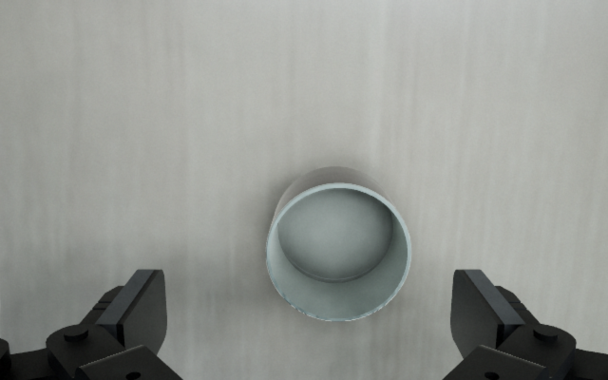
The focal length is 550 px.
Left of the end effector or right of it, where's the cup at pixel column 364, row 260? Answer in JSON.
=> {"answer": "right"}
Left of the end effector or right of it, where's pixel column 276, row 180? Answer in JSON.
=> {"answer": "left"}
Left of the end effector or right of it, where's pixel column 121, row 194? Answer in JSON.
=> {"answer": "left"}
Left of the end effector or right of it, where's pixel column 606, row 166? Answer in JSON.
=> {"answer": "right"}
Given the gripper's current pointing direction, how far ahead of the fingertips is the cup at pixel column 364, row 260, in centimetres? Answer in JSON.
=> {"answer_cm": 8.6}
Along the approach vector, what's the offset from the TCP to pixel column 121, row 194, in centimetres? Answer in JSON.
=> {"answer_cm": 9.1}
